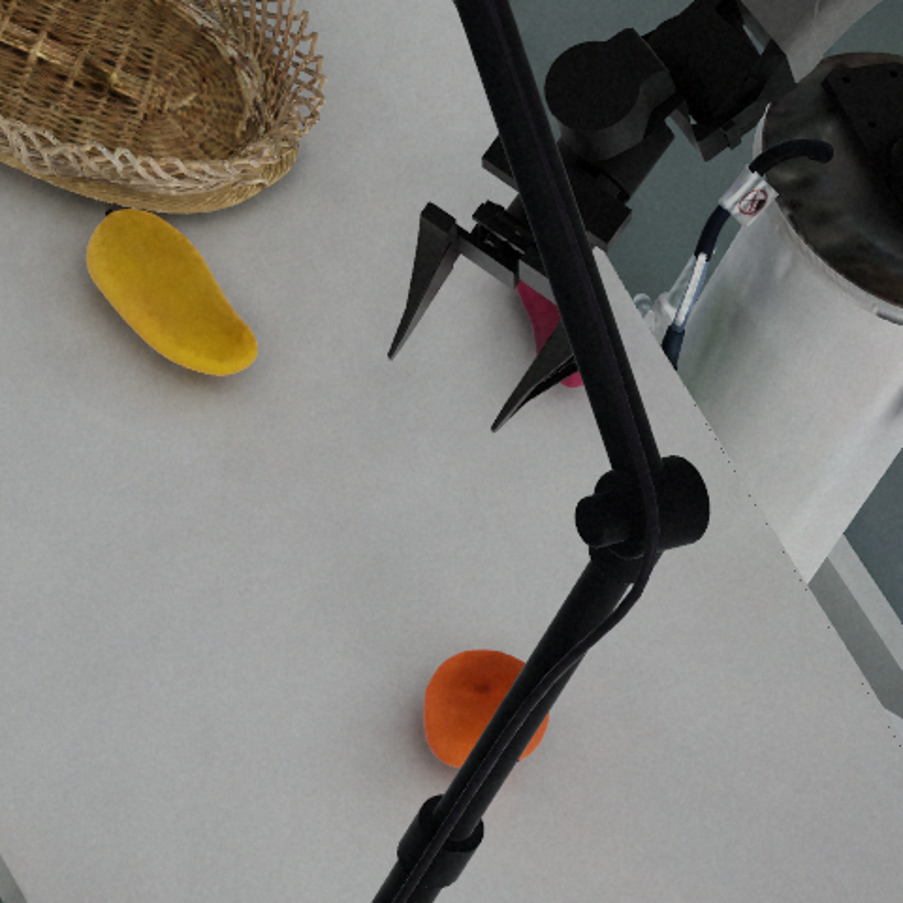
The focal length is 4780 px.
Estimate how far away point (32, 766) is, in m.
2.761
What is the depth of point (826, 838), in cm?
291.5
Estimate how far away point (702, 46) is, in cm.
287.7
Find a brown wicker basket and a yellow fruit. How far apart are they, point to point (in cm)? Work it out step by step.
Brown wicker basket: pixel (164, 125), depth ~ 308.0 cm
Yellow fruit: pixel (164, 300), depth ~ 294.5 cm
Gap in the image plane ~ 11.7 cm
Depth gap = 308.0 - 294.5 = 13.5 cm
Distance = sqrt(gap in the image plane**2 + depth gap**2) = sqrt(11.7**2 + 13.5**2) = 17.9 cm
